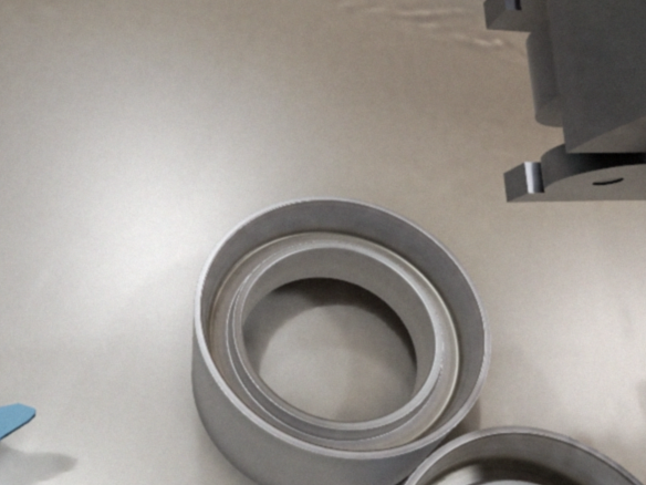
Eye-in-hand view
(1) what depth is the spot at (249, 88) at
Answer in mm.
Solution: It's roughly 231 mm from the lens.
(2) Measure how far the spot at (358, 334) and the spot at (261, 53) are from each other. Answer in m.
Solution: Around 0.13 m.
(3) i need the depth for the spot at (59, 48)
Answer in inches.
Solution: Estimated at 9 in.
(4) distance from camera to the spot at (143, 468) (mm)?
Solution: I'd say 138 mm.
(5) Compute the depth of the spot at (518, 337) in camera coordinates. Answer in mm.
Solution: 181 mm, roughly.
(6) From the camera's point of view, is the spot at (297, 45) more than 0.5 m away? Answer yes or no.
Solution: no
